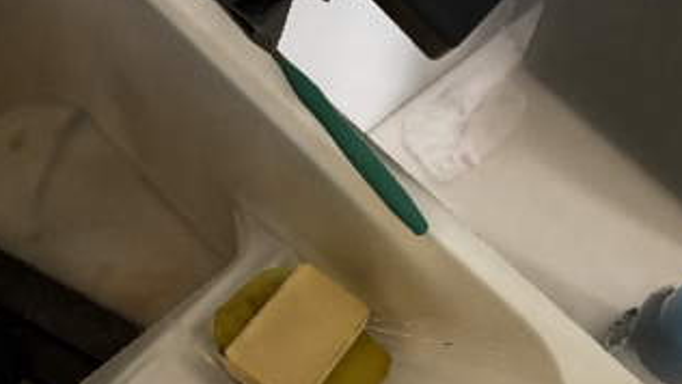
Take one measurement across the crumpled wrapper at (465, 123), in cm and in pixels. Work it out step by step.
Real size ≈ 13.8 cm
Endpoints: (439, 95), (489, 150)
Size in the image = √((489 − 439)² + (150 − 95)²) = 74 px
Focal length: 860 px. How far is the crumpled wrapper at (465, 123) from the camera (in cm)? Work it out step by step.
Distance = focal length × real size / size in the image = 860 × 13.8 / 74 = 160.4 cm
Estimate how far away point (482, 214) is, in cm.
141.7
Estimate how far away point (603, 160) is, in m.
1.524
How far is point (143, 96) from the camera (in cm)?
58.5
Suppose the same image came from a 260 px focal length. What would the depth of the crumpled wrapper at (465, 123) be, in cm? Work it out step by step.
Distance = focal length × real size / size in the image = 260 × 13.8 / 74 = 48.5 cm
